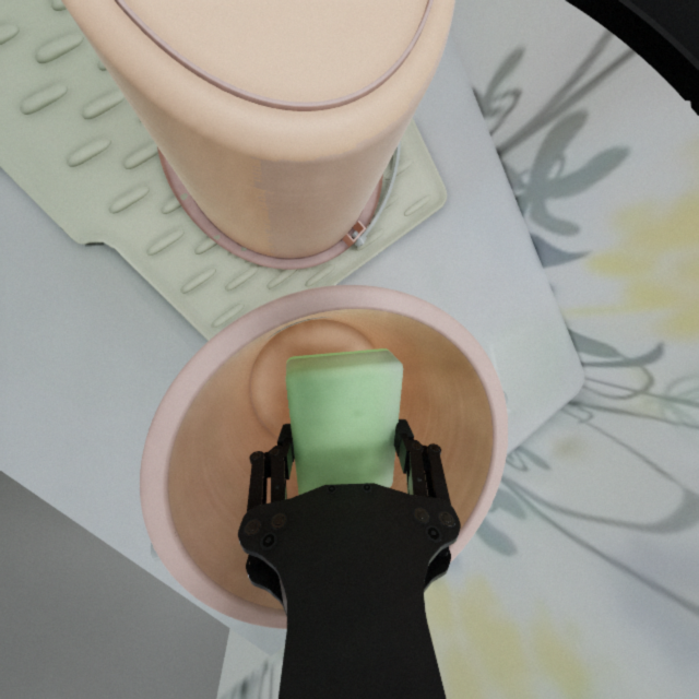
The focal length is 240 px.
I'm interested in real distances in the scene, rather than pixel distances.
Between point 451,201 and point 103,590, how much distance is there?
1754 millimetres

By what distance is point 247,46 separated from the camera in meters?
0.082

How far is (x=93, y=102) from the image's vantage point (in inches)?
7.52

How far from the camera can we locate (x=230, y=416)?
0.633 feet

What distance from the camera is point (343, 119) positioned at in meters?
0.093

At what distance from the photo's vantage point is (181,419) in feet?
0.335

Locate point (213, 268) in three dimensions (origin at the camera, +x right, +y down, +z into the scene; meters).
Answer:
(-0.129, -0.077, 0.229)

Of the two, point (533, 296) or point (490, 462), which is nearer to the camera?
point (490, 462)

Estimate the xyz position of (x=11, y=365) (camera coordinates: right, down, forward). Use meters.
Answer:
(-0.295, 0.014, 0.211)

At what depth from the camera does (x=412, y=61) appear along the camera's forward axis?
0.311ft

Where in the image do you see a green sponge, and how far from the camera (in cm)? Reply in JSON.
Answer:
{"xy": [334, 407], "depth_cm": 14.4}

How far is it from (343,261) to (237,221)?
11.5 centimetres

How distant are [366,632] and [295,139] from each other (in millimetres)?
166

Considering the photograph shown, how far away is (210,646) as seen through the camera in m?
1.141

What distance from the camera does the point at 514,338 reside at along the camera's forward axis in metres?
0.331

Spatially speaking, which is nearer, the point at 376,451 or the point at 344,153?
the point at 344,153

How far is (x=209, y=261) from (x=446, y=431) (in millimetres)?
257

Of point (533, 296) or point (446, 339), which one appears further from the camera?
point (533, 296)
